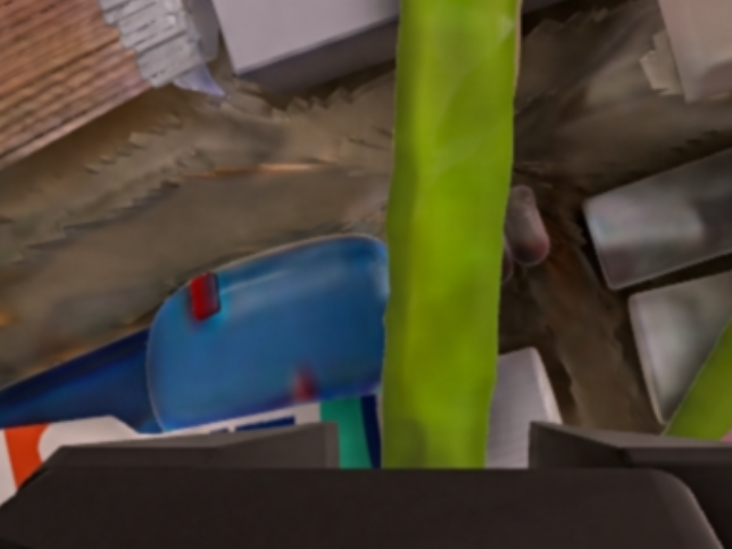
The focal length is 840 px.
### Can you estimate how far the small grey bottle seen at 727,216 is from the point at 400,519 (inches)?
5.6 in

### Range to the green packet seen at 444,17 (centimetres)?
16.3 cm

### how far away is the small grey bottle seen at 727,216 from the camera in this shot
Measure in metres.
0.190 m

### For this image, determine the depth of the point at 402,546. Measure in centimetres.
7.6 cm

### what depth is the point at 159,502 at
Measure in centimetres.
8.4 cm

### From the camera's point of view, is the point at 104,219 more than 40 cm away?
no

